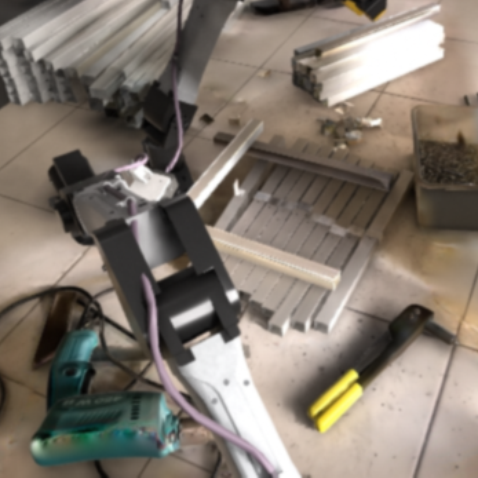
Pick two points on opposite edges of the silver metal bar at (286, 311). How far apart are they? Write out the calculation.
Real span ≈ 9.5 cm
Edge pixels: (272, 333), (307, 281)
Span in the image = √((307 - 272)² + (333 - 281)²) = 63 px
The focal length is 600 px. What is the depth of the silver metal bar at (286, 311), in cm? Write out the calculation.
Distance from the camera = focal length · real span / span in the image = 600 · 9.5 / 63 = 90.5 cm
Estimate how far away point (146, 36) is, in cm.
138.5
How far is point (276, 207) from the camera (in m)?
1.040
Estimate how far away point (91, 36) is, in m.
1.346
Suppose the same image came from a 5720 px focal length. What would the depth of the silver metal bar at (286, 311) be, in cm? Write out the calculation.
Distance from the camera = focal length · real span / span in the image = 5720 · 9.5 / 63 = 862.5 cm
